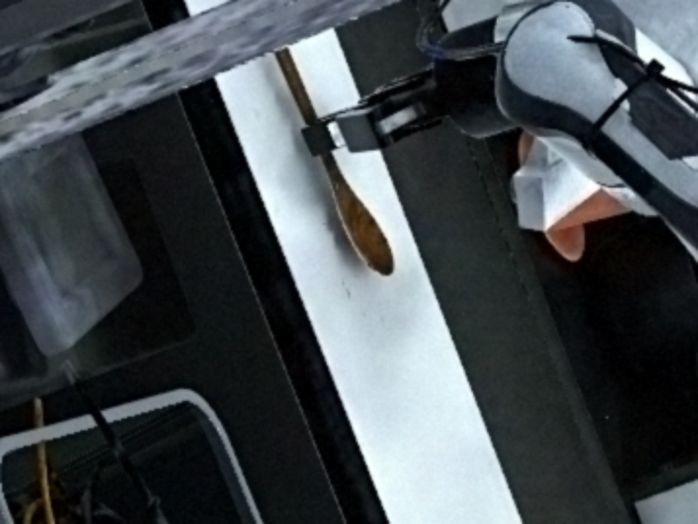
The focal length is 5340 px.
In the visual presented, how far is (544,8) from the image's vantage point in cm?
343.0

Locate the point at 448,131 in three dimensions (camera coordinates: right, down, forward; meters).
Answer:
(0.071, -0.093, 3.822)

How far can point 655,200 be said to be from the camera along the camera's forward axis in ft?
10.934

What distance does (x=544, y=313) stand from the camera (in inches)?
149.66

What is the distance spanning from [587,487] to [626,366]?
0.355 feet

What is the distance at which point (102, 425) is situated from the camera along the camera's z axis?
377.6cm

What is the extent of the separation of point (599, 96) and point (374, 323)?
1.262ft

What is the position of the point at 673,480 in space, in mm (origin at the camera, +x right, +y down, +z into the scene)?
(231, 155, 3800)

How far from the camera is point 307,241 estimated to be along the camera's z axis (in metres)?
3.647

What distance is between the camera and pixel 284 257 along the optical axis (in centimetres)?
359.8

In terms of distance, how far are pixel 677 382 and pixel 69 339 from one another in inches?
17.98

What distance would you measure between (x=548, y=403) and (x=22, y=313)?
1.258 ft

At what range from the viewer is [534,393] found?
382.0 centimetres

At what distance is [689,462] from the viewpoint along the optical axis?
380.9 centimetres

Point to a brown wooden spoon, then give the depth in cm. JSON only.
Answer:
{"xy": [370, 245], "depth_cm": 371.4}
